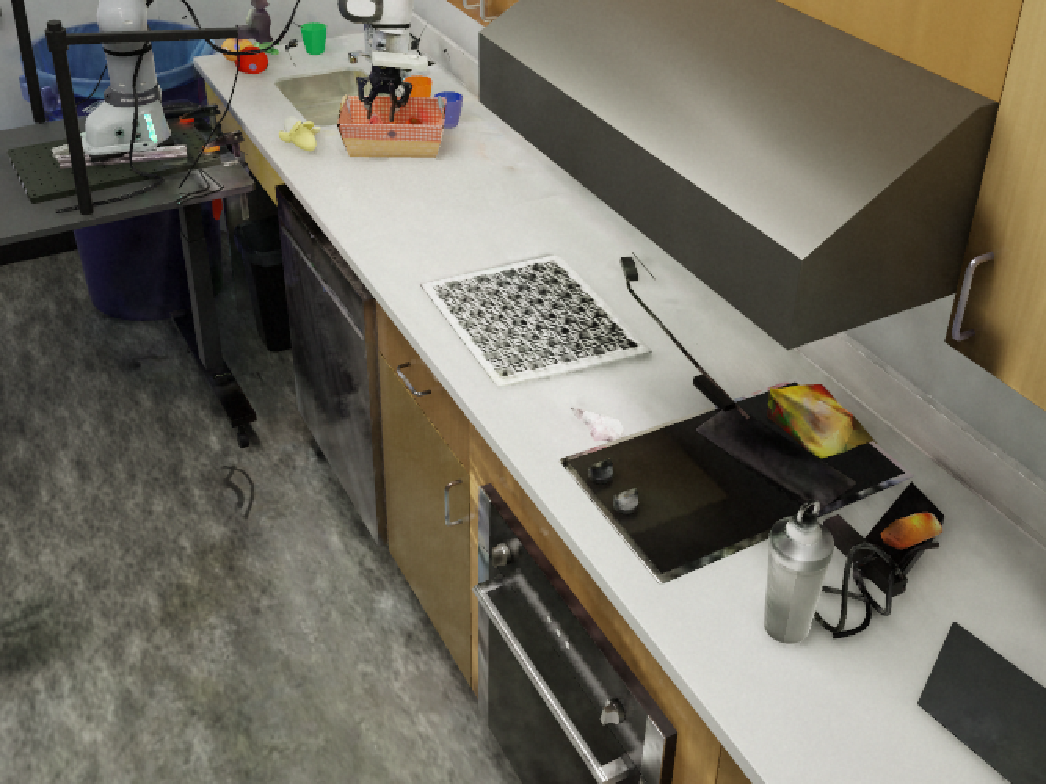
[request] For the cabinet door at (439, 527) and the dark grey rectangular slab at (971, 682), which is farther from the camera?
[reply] The cabinet door.
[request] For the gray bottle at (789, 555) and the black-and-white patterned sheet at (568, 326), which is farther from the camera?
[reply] The black-and-white patterned sheet.
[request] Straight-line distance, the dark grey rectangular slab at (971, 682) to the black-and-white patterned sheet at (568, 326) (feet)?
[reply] 3.2 ft.
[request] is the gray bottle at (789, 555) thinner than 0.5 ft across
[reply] Yes.
